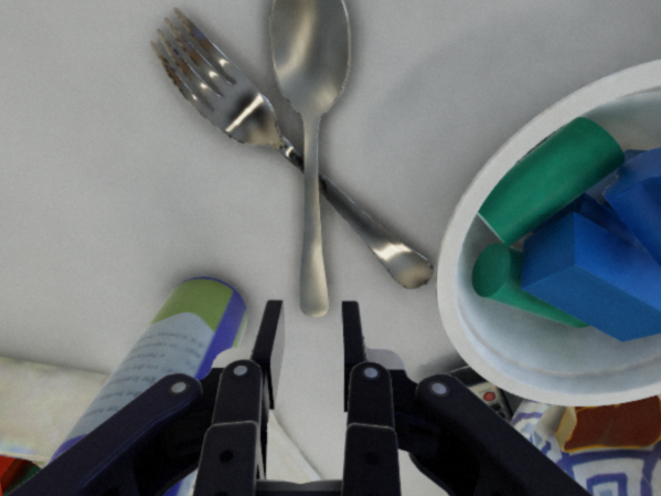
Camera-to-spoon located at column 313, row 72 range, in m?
Relative to the camera, the spoon located at column 313, row 72 sits at a depth of 0.175 m.
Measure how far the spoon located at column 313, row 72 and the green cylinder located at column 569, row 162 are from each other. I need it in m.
The spoon located at column 313, row 72 and the green cylinder located at column 569, row 162 are 0.121 m apart.
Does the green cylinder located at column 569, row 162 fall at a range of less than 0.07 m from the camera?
No
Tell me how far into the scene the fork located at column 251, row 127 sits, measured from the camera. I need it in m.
The camera is separated from the fork located at column 251, row 127 by 0.174 m.
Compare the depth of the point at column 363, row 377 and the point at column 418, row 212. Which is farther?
As for the point at column 363, row 377 and the point at column 418, row 212, the farther away is the point at column 418, row 212.
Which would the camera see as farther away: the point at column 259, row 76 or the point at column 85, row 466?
Of the point at column 259, row 76 and the point at column 85, row 466, the more distant from the viewpoint is the point at column 259, row 76.
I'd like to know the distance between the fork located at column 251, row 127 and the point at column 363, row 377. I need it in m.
The fork located at column 251, row 127 and the point at column 363, row 377 sit about 0.123 m from each other.
